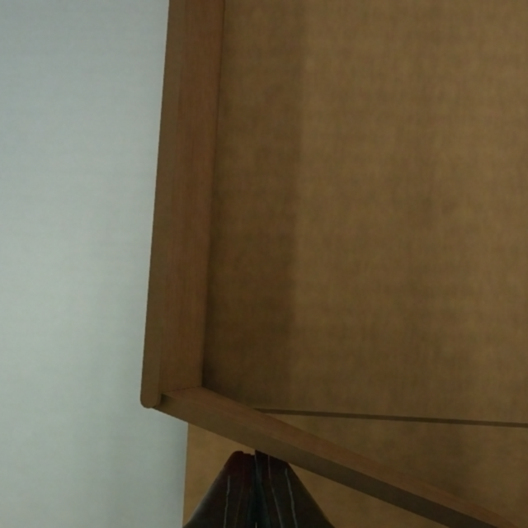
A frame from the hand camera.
Compute the distance between the fingertips and pixel column 321, row 333.
A. 12 cm B. 5 cm C. 8 cm D. 3 cm

B. 5 cm

Based on this wrist cam shot, is pixel column 438, row 526 left of where the TCP is now?
A. Yes B. No

B. No

Along the viewing direction, how far away is pixel column 438, row 526?
A. 16 cm B. 11 cm C. 39 cm D. 25 cm

A. 16 cm

